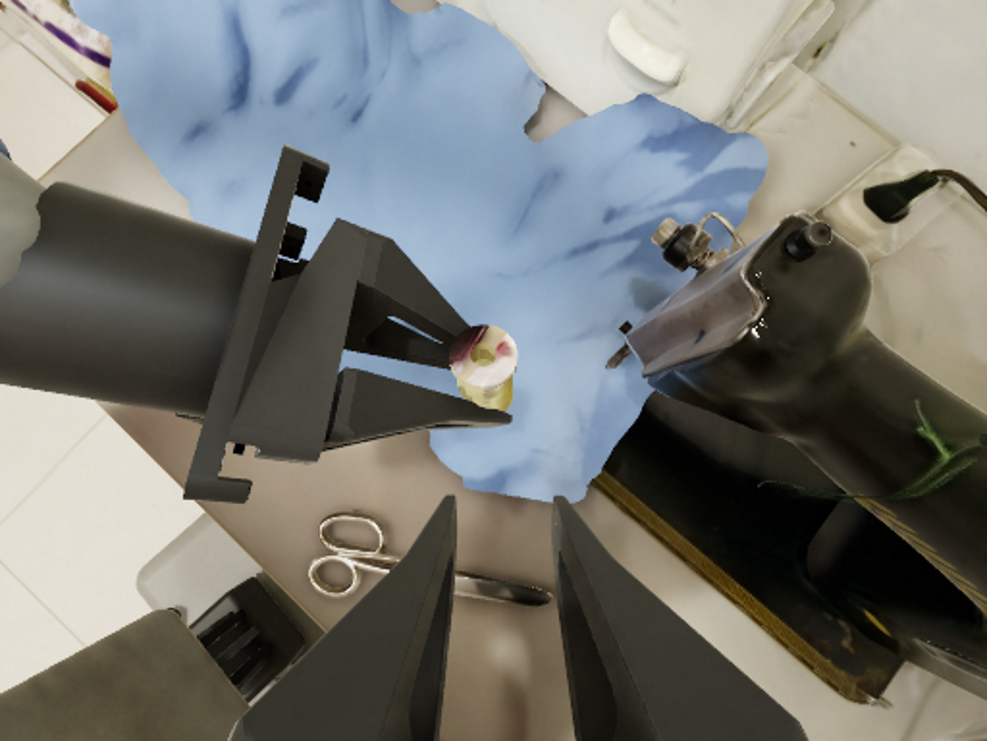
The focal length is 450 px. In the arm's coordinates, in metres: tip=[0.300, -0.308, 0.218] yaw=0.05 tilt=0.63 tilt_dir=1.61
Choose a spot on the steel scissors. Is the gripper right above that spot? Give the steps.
Steel scissors: pixel (369, 558)
Spot straight below the gripper: (495, 461)
Offset right in the picture ≈ -0.093 m
Offset up in the picture ≈ -0.071 m
Picture right, in the arm's axes = (cos(yaw), sin(yaw)) = (cos(0.05), sin(0.05)) = (0.999, 0.050)
Picture up, in the arm's axes = (-sin(yaw), cos(yaw)) = (-0.050, 0.999)
Move = offset right * picture right + offset up * picture up = -0.093 * (0.999, 0.050) + (-0.071) * (-0.050, 0.999) = (-0.089, -0.076) m
Goal = tip + move = (0.300, -0.308) + (-0.089, -0.076) = (0.211, -0.384) m
Distance to move = sqrt((-0.089)^2 + (-0.076)^2) = 0.117 m
Lined up (within 0.02 m)? 0.117 >= 0.02, so no
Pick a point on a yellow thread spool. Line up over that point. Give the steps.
Yellow thread spool: pixel (486, 386)
Spot straight below the gripper: (495, 461)
Offset right in the picture ≈ -0.005 m
Offset up in the picture ≈ 0.036 m
Picture right, in the arm's axes = (cos(yaw), sin(yaw)) = (cos(0.05), sin(0.05)) = (0.999, 0.050)
Picture up, in the arm's axes = (-sin(yaw), cos(yaw)) = (-0.050, 0.999)
Move = offset right * picture right + offset up * picture up = -0.005 * (0.999, 0.050) + 0.036 * (-0.050, 0.999) = (-0.007, 0.036) m
Goal = tip + move = (0.300, -0.308) + (-0.007, 0.036) = (0.293, -0.272) m
Distance to move = sqrt((-0.007)^2 + 0.036^2) = 0.037 m
Lined up to begin with (within 0.02 m)? 0.037 >= 0.02, so no
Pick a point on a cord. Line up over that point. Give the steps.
Cord: pixel (980, 201)
Spot straight below the gripper: (495, 461)
Offset right in the picture ≈ 0.276 m
Offset up in the picture ≈ 0.152 m
Picture right, in the arm's axes = (cos(yaw), sin(yaw)) = (cos(0.05), sin(0.05)) = (0.999, 0.050)
Picture up, in the arm's axes = (-sin(yaw), cos(yaw)) = (-0.050, 0.999)
Move = offset right * picture right + offset up * picture up = 0.276 * (0.999, 0.050) + 0.152 * (-0.050, 0.999) = (0.268, 0.166) m
Goal = tip + move = (0.300, -0.308) + (0.268, 0.166) = (0.568, -0.142) m
Distance to move = sqrt(0.268^2 + 0.166^2) = 0.315 m
Lined up to begin with (within 0.02 m)? 0.315 >= 0.02, so no
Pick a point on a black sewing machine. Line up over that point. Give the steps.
Black sewing machine: pixel (841, 554)
Spot straight below the gripper: (495, 461)
Offset right in the picture ≈ 0.244 m
Offset up in the picture ≈ -0.064 m
Picture right, in the arm's axes = (cos(yaw), sin(yaw)) = (cos(0.05), sin(0.05)) = (0.999, 0.050)
Picture up, in the arm's axes = (-sin(yaw), cos(yaw)) = (-0.050, 0.999)
Move = offset right * picture right + offset up * picture up = 0.244 * (0.999, 0.050) + (-0.064) * (-0.050, 0.999) = (0.247, -0.052) m
Goal = tip + move = (0.300, -0.308) + (0.247, -0.052) = (0.547, -0.360) m
Distance to move = sqrt(0.247^2 + (-0.052)^2) = 0.252 m
Lined up to begin with (within 0.02 m)? 0.252 >= 0.02, so no
